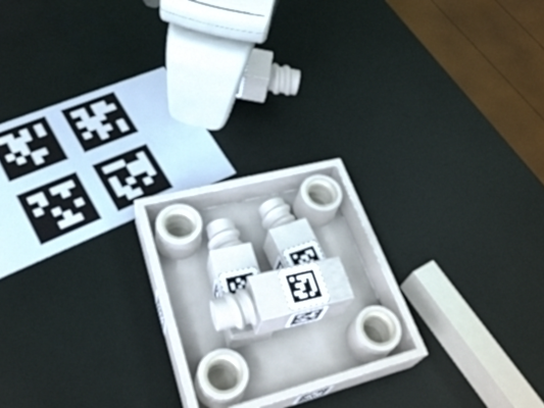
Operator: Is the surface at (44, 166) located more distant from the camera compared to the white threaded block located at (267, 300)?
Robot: yep
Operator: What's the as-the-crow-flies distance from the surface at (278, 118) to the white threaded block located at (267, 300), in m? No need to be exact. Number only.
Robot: 0.21
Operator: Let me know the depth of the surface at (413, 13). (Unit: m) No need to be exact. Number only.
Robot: 1.73
